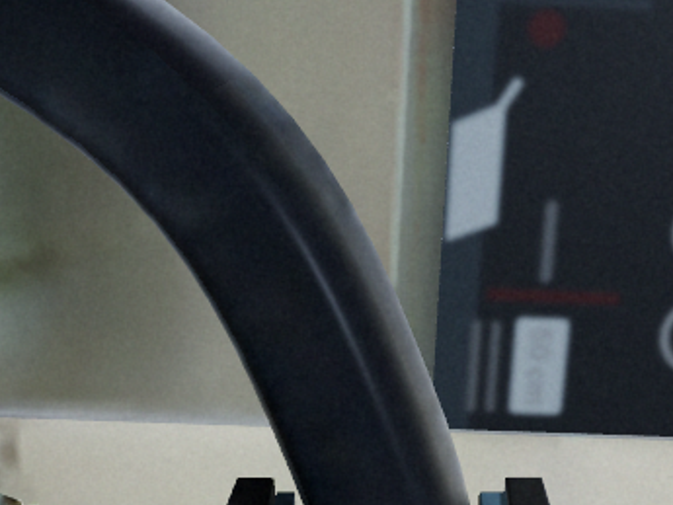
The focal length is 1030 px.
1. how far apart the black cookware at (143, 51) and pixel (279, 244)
roughly 2.1 centimeters
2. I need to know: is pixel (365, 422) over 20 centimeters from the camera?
no
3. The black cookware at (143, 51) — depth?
roughly 9.4 centimeters
